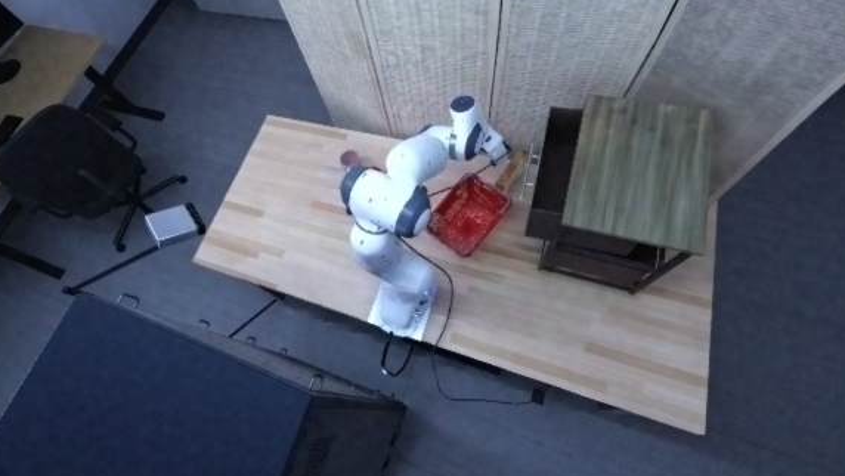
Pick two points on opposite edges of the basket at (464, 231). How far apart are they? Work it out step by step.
Actual size ≈ 28.2 cm
Edge pixels: (443, 244), (491, 184)
Size in the image = √((491 − 443)² + (244 − 184)²) = 77 px
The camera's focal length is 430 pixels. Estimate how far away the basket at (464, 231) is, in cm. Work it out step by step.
Distance = focal length × actual size ÷ size in the image = 430 × 28.2 ÷ 77 = 157.5 cm
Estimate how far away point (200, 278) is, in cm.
263.7
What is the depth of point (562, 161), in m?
1.376
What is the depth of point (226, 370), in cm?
83.6
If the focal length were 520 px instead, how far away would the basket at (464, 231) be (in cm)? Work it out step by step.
Distance = focal length × actual size ÷ size in the image = 520 × 28.2 ÷ 77 = 190.4 cm
